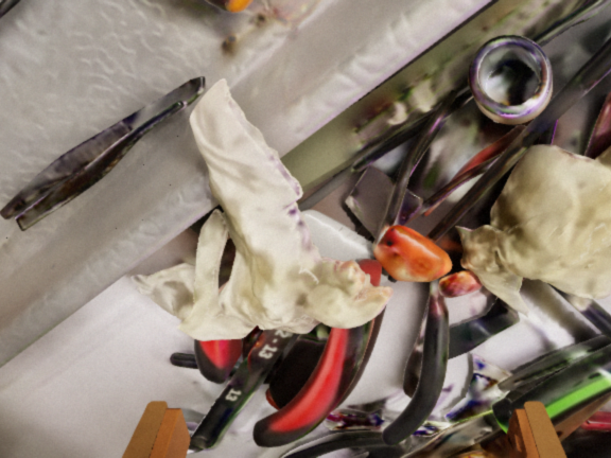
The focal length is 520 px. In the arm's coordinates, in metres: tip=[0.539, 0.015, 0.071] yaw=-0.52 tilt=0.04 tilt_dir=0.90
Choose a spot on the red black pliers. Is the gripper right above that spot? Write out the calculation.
Red black pliers: at (330, 367)
Spot straight below the gripper: (347, 304)
Error right in the image ≈ -0.006 m
Error up in the image ≈ -0.030 m
Image right, in the arm's axes = (cos(yaw), sin(yaw)) = (cos(-0.52), sin(-0.52)) = (0.868, -0.497)
Image up, in the arm's axes = (-sin(yaw), cos(yaw)) = (0.497, 0.868)
Move = error right × image right + error up × image up = -0.006 × (0.868, -0.497) + (-0.030) × (0.497, 0.868) = (-0.020, -0.023) m
Goal = tip + move = (0.539, 0.015) + (-0.020, -0.023) = (0.519, -0.008) m
Distance to move = √((-0.020)² + (-0.023)²) = 0.030 m
Lined up (within 0.02 m)? 0.030 ≥ 0.02, so no
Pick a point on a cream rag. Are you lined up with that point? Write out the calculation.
Cream rag: at (268, 270)
Spot straight below the gripper: (347, 304)
Error right in the image ≈ -0.022 m
Error up in the image ≈ 0.014 m
Image right, in the arm's axes = (cos(yaw), sin(yaw)) = (cos(-0.52), sin(-0.52)) = (0.868, -0.497)
Image up, in the arm's axes = (-sin(yaw), cos(yaw)) = (0.497, 0.868)
Move = error right × image right + error up × image up = -0.022 × (0.868, -0.497) + 0.014 × (0.497, 0.868) = (-0.012, 0.023) m
Goal = tip + move = (0.539, 0.015) + (-0.012, 0.023) = (0.527, 0.038) m
Distance to move = √((-0.012)² + 0.023²) = 0.026 m
Lined up (within 0.02 m)? 0.026 ≥ 0.02, so no
